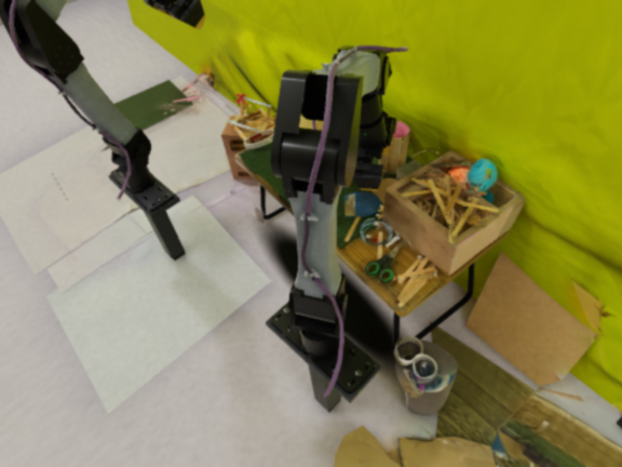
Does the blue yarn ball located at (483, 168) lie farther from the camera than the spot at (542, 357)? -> no
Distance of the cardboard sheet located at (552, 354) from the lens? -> around 0.945 m
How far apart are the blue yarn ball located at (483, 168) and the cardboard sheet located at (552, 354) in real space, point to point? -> around 0.442 m
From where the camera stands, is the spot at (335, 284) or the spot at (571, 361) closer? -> the spot at (335, 284)
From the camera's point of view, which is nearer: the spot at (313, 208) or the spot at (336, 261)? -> the spot at (313, 208)
